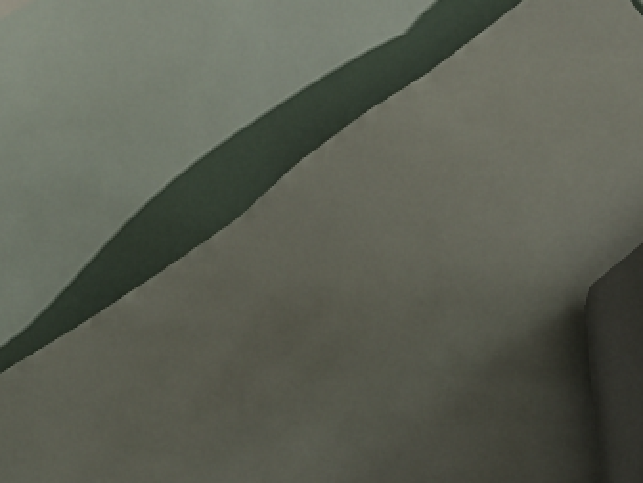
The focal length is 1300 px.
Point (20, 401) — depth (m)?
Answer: 0.080 m
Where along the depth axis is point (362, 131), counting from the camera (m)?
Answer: 0.085 m
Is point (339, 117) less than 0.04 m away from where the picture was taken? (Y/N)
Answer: N
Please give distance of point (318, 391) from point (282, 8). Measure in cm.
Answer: 2.8 cm
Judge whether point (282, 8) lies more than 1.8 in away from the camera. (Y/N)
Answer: Y
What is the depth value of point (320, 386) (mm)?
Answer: 78 mm
